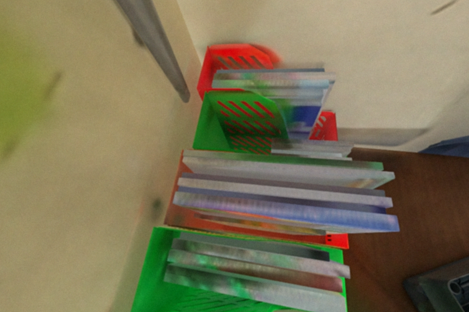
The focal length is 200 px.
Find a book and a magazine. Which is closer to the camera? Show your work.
Book: at (318, 75), depth ≈ 33.3 cm
Magazine: at (289, 229), depth ≈ 23.8 cm
Depths: 23.8 < 33.3
Answer: magazine
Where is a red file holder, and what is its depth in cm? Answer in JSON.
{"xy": [243, 49], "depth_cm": 33.6}
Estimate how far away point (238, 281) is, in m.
0.233
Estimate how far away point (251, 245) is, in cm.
26.2
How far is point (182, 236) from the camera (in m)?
0.279
